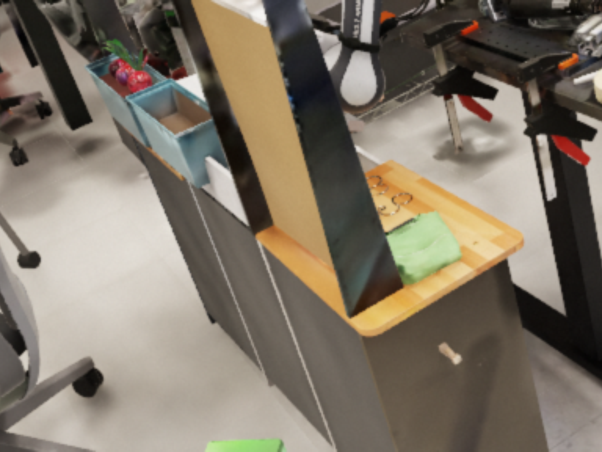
The green cloth @ (431, 239) vs the red plant @ (141, 79), which is nearer the lens? Tell me briefly. -> The green cloth, I think.
Is the point at (422, 229) nearer the camera than the point at (289, 336) is? Yes or no? -> Yes
Pick the farther one: the point at (293, 382) or the point at (182, 10). Answer in a sentence. -> It's the point at (293, 382).
Give the depth of the point at (276, 237) relative to the camera. Measure in m. Tell me briefly. -> 1.8 metres, roughly.
Guess how far the point at (286, 380) is from the lens. Measure in m. Answer in a sentence. -> The depth is 2.2 metres.
